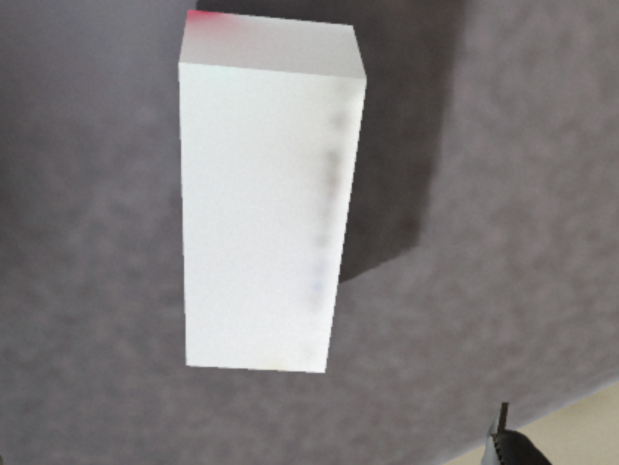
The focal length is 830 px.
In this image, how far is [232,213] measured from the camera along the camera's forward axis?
149 millimetres

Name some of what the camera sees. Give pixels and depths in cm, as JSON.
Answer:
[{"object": "white rectangular block", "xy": [270, 146], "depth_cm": 14.1}]

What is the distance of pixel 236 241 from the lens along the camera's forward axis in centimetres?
15.2

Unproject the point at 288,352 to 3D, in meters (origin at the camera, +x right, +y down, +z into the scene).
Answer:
(-0.004, 0.024, 0.169)

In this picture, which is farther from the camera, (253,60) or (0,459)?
(253,60)

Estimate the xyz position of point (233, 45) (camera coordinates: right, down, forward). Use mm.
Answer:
(-13, -32, 139)

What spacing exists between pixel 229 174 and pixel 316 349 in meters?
0.045

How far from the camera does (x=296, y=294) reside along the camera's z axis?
0.161 m

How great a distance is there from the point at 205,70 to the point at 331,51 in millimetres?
23

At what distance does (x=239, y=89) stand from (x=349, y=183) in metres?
0.026

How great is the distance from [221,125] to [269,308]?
0.135 ft

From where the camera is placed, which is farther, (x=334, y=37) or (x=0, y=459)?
(x=334, y=37)

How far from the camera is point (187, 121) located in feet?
0.450

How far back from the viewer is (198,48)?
13.6 cm

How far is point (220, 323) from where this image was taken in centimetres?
16.4

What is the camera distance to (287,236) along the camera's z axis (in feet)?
0.500

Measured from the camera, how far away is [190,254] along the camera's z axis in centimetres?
15.3
